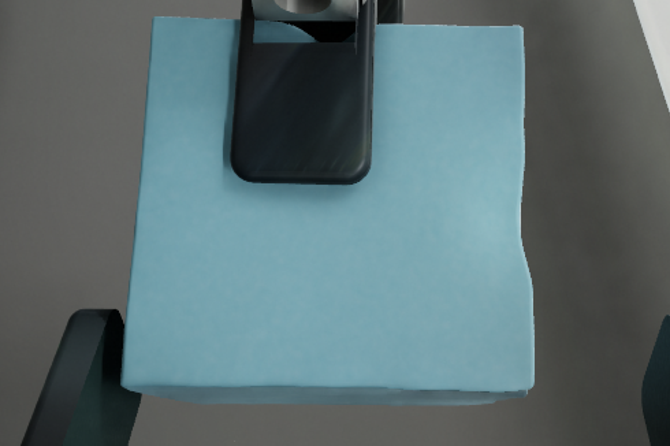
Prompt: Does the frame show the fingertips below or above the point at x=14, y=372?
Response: Above

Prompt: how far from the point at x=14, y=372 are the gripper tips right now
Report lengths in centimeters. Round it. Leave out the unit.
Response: 25

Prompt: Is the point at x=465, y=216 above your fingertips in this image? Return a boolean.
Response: True

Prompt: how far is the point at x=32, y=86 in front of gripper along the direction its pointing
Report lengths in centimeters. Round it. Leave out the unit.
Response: 24

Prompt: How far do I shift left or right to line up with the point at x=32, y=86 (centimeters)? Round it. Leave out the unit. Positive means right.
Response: -17

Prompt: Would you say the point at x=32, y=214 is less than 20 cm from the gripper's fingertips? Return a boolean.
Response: False

